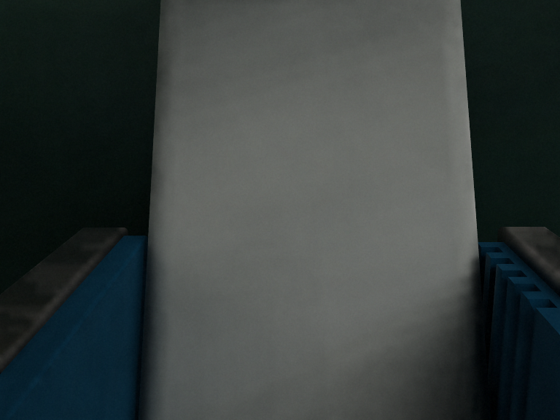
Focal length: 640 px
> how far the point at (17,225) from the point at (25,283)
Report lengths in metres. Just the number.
0.074
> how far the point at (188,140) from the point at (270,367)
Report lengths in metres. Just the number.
0.029
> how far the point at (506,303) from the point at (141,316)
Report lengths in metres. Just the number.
0.042
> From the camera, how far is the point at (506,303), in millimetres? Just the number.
67
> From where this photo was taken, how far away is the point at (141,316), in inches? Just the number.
3.0
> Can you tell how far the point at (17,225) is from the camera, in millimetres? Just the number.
131
